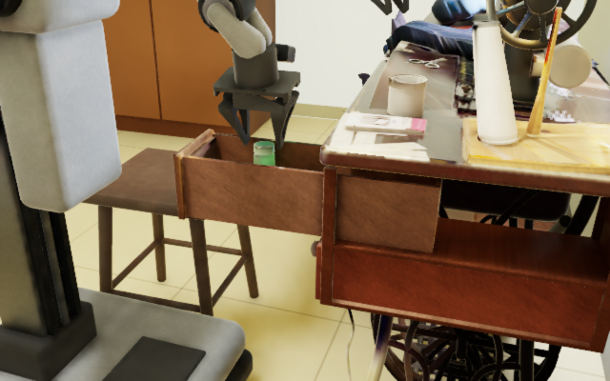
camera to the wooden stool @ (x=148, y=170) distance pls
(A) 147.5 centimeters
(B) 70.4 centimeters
(A) 147.5 centimeters

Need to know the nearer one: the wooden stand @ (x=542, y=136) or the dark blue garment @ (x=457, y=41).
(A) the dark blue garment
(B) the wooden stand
(B) the wooden stand

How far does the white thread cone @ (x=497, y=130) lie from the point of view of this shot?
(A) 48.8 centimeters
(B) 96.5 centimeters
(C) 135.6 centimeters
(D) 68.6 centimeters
(D) 68.6 centimeters

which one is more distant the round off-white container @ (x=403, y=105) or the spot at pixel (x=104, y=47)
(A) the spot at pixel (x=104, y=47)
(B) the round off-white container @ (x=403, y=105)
(A) the spot at pixel (x=104, y=47)

